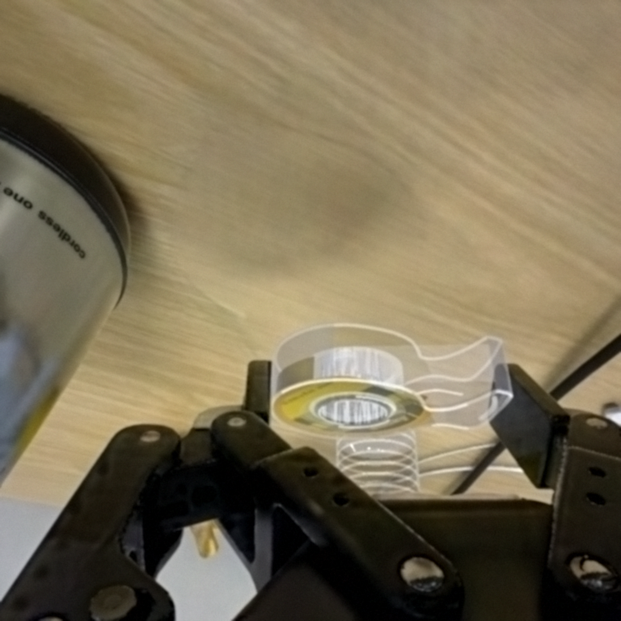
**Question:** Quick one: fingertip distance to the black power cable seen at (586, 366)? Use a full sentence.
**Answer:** The gap from the gripper tips to the black power cable seen at (586, 366) is around 20.1 centimetres.

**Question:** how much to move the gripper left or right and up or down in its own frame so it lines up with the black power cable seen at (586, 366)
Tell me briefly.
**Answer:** It's 15.1 centimetres right and 5.2 centimetres down.

